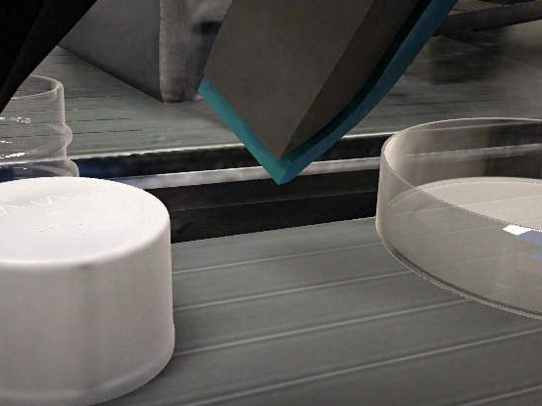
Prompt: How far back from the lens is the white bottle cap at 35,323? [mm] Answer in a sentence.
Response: The image puts the white bottle cap at 35,323 at a depth of 125 mm.

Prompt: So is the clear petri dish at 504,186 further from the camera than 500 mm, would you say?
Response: no

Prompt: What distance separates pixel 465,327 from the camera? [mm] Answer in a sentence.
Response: The distance between the lens and pixel 465,327 is 161 mm.

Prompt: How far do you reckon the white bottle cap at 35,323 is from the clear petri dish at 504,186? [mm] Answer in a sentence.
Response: The 3D distance between the white bottle cap at 35,323 and the clear petri dish at 504,186 comes to 151 mm.

